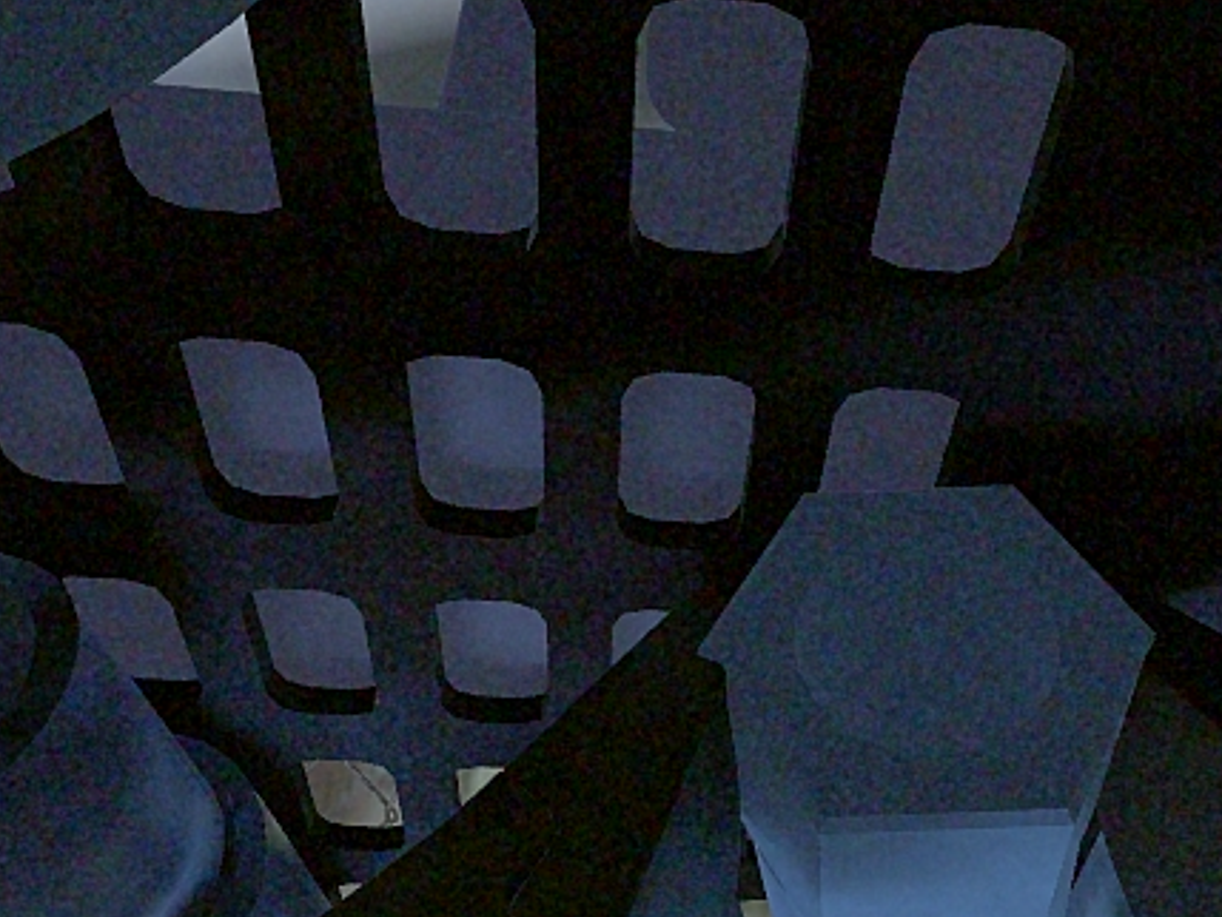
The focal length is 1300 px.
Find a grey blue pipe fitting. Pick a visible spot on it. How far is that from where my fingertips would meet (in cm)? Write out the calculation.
Where the fingertips would meet: pixel (878, 649), depth ≈ 11.0 cm
Grey blue pipe fitting: pixel (978, 784), depth ≈ 8.4 cm
Ahead = object depth − fingertip depth = 8.4 − 11.0 = -2.6 cm
Right of the fingertips ≈ 0.4 cm
Down from the fingertips ≈ 0.5 cm
Straight-line distance = √(ahead² + right² + down²) = √((-2.6)² + 0.4² + 0.5²) = 2.7 cm
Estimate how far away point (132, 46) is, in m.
0.045
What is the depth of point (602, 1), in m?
0.073
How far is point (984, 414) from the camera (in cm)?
9.7
